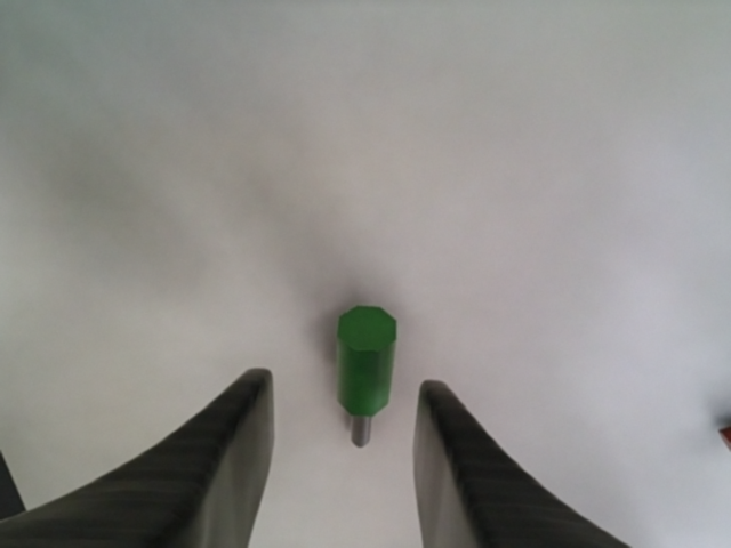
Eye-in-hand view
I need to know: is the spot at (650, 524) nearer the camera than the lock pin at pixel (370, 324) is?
no
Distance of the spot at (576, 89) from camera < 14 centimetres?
yes
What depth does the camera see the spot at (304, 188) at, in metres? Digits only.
0.110
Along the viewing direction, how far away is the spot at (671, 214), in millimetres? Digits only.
110
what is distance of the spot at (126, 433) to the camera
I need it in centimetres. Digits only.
16.0
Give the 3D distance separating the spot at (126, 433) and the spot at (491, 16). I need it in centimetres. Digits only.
15.8
